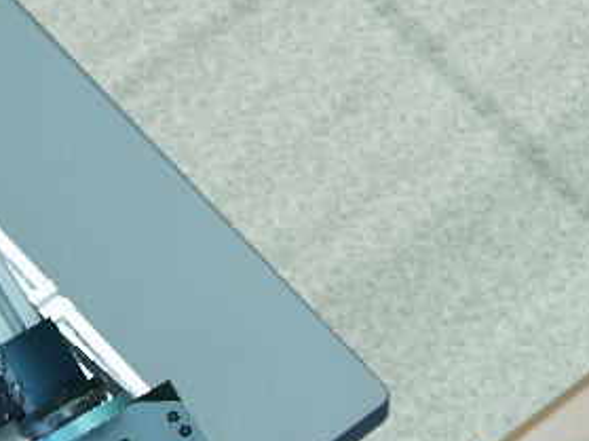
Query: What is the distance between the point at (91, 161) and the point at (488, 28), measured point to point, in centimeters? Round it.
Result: ~90 centimeters
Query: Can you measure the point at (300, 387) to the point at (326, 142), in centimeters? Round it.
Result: Looks like 88 centimeters.
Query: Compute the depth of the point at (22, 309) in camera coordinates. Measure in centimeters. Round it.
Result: Approximately 168 centimeters.
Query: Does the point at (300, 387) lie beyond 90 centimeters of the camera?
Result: Yes.
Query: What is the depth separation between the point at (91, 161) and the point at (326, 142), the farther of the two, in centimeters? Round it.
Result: Something like 81 centimeters.
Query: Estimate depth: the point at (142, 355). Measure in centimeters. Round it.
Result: Roughly 209 centimeters.
